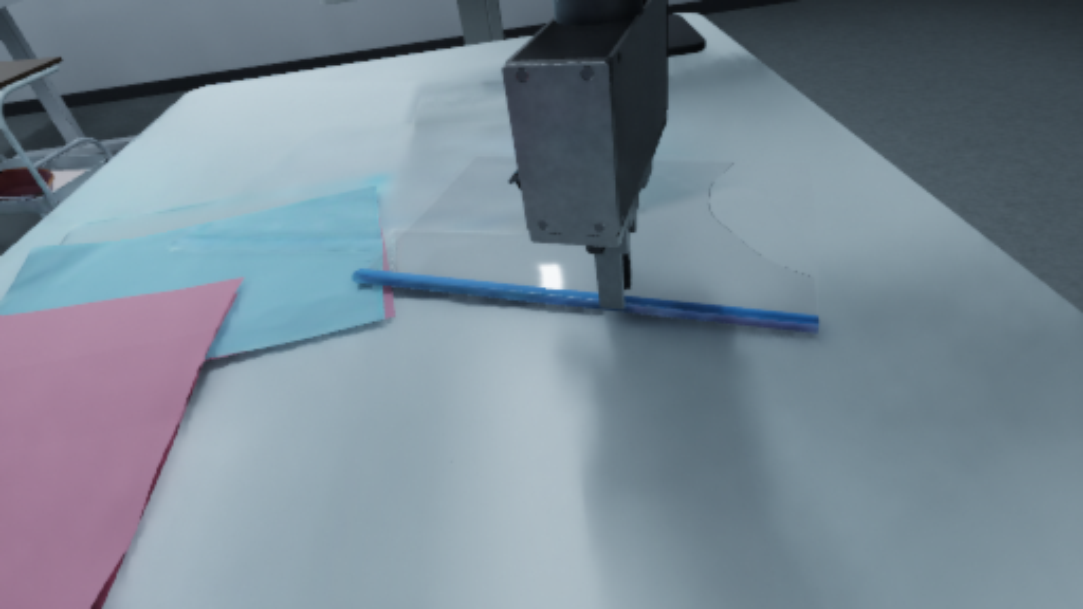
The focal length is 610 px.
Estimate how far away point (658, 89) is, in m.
0.343
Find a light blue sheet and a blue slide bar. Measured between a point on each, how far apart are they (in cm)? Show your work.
Light blue sheet: at (311, 263), depth ≈ 48.4 cm
Blue slide bar: at (574, 297), depth ≈ 39.7 cm
Gap in the image plane ≈ 20.6 cm
Depth gap = 48.4 − 39.7 = 8.7 cm
Total distance = √(gap in the image plane² + depth gap²) = √(20.6² + 8.7²) = 22.4 cm
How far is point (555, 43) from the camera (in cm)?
25.7
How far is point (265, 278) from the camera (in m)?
0.475
